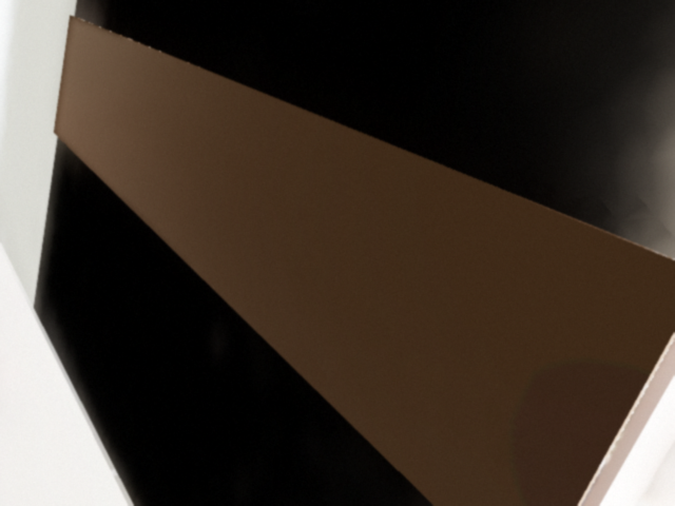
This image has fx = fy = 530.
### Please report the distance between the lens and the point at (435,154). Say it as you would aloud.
three feet

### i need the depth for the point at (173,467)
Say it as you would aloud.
five feet

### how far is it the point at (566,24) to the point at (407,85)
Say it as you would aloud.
one foot

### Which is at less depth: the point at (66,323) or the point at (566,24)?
the point at (566,24)

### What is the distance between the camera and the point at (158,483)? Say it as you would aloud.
five feet

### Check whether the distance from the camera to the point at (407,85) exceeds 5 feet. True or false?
false

